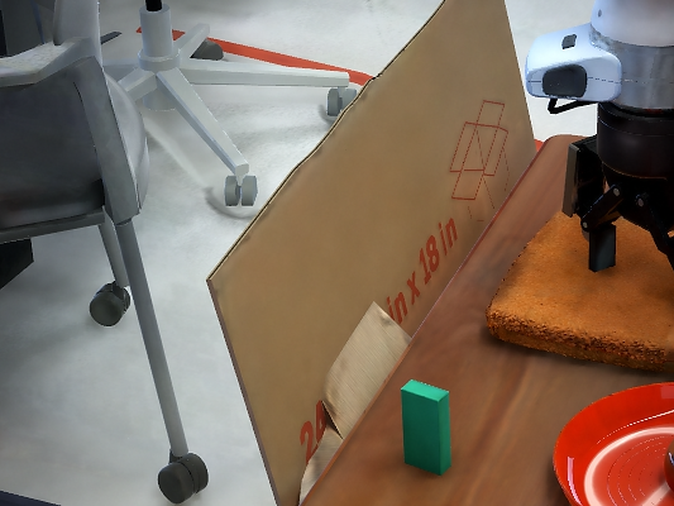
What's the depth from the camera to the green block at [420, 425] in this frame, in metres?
1.28 meters
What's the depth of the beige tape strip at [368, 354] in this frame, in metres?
1.40 meters
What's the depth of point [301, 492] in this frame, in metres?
1.29 meters
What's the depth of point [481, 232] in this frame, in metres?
1.64 meters
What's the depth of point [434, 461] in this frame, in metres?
1.28 meters
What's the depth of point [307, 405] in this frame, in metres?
1.32 meters
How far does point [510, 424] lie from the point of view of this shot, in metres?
1.33 meters
